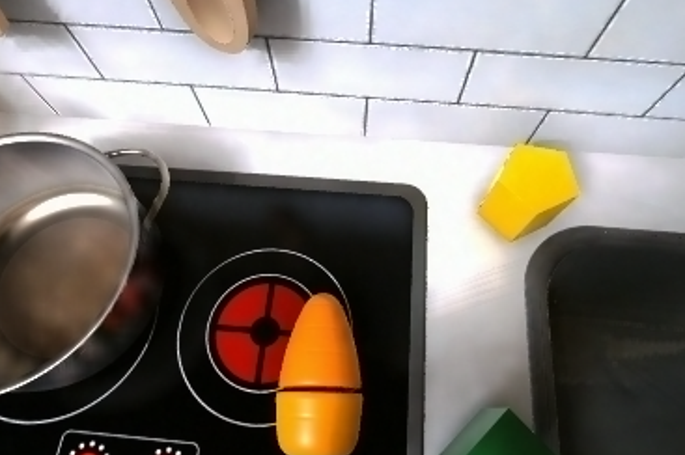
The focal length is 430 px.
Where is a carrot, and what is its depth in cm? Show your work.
Position in the image: (320, 321)
Endpoints: (319, 389), (322, 292)
Apparent size = √((322 − 319)² + (389 − 292)²) = 97 px
Real size ≈ 4.4 cm
Distance = focal length × real size ÷ apparent size = 430 × 4.4 ÷ 97 = 19.5 cm
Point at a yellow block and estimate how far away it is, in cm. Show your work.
Position in the image: (512, 193)
Endpoints: (494, 229), (564, 151)
Apparent size = √((564 − 494)² + (229 − 151)²) = 105 px
Real size ≈ 5.3 cm
Distance = focal length × real size ÷ apparent size = 430 × 5.3 ÷ 105 = 21.7 cm
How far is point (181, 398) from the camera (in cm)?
21.1
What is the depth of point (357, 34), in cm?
19.6
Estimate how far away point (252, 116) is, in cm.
26.0
